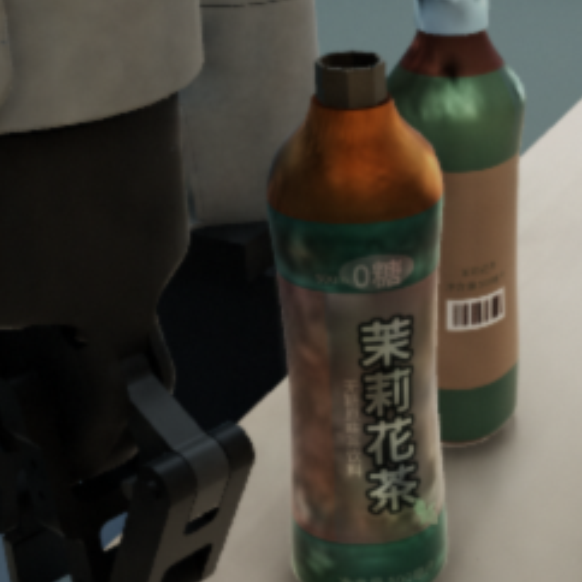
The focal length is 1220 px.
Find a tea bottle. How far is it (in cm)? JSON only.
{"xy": [383, 275], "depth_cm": 42.1}
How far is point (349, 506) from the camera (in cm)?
46.2
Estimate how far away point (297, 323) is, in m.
0.437
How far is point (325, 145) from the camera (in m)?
0.412
